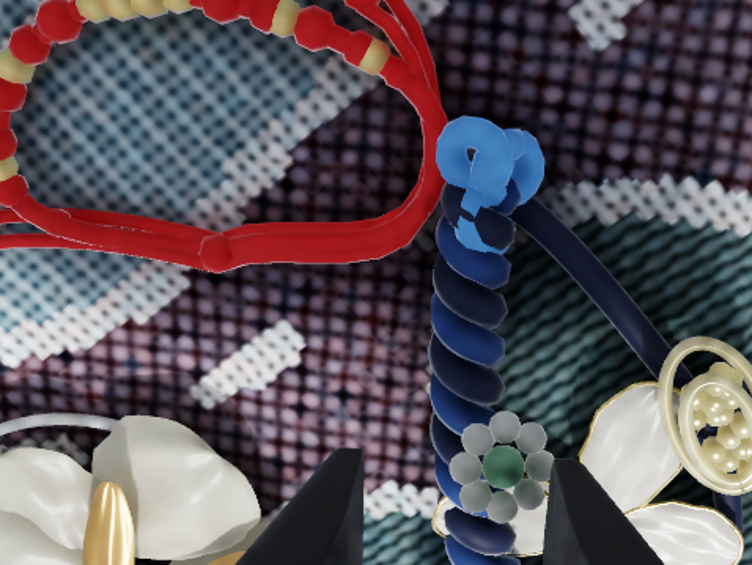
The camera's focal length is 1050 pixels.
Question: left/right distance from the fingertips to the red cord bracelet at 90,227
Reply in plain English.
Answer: The arm's lateral step to align the jaws with the red cord bracelet is 4.7 centimeters to the left.

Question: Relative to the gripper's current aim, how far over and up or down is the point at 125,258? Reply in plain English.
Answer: The alignment correction needed for the point at 125,258 in the gripper frame is 4.4 centimeters to the left and 1.3 centimeters up.

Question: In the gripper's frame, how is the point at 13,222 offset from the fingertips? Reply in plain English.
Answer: The fingertips will meet the point at 13,222 after a gripper-frame move of 5.8 centimeters to the left, 1.8 centimeters up and 3.0 centimeters forward.

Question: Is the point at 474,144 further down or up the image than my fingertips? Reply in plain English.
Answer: In the image, the point at 474,144 appears further up.

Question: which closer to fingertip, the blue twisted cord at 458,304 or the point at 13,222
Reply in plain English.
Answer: In the comparison of the blue twisted cord at 458,304 and the point at 13,222, the gripper's nearest is the blue twisted cord at 458,304.

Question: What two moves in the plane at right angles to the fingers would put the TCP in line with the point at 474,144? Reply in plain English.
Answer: Before approaching the point at 474,144, the arm must first move 0.2 centimeters to the right and 3.3 centimeters up.

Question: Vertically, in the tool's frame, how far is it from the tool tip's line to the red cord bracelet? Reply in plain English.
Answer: In the wrist camera image, the vertical offset of the red cord bracelet from the gripper's pointing line is 1.9 centimeters up.

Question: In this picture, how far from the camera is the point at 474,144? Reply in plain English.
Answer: The estimated depth of the point at 474,144 from the camera is 12.3 centimeters.

